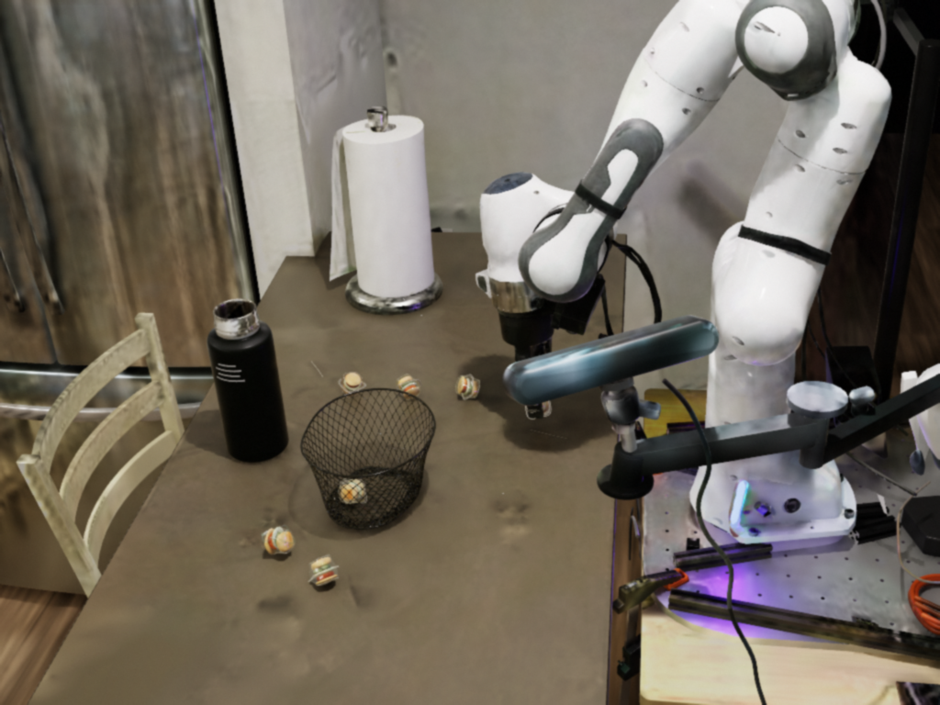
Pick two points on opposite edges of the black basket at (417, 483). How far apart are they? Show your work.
True span ≈ 17.7 cm
Opposite edges: (316, 480), (435, 428)
Span in the image = √((435 − 316)² + (480 − 428)²) = 130 px
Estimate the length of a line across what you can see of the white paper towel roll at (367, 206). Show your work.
True span ≈ 17.1 cm
Opposite edges: (332, 206), (429, 206)
Span in the image = 429 − 332 = 97 px
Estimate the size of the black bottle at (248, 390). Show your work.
True span ≈ 23.7 cm
Opposite edges: (232, 299), (262, 461)
Span in the image = √((262 − 232)² + (461 − 299)²) = 165 px
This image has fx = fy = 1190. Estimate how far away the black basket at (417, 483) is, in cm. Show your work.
Distance = focal length × true span ÷ span in the image = 1190 × 17.7 ÷ 130 = 162.0 cm
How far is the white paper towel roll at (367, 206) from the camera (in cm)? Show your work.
Distance = focal length × true span ÷ span in the image = 1190 × 17.1 ÷ 97 = 209.8 cm
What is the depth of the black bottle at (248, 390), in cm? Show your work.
Distance = focal length × true span ÷ span in the image = 1190 × 23.7 ÷ 165 = 170.9 cm
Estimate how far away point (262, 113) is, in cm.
214.6
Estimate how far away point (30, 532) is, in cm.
268.2
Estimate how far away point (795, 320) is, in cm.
138.3
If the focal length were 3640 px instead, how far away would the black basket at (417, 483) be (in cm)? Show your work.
Distance = focal length × true span ÷ span in the image = 3640 × 17.7 ÷ 130 = 495.6 cm
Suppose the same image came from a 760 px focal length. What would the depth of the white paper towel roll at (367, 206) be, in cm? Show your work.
Distance = focal length × true span ÷ span in the image = 760 × 17.1 ÷ 97 = 134.0 cm
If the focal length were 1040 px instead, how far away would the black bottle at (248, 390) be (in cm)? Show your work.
Distance = focal length × true span ÷ span in the image = 1040 × 23.7 ÷ 165 = 149.4 cm
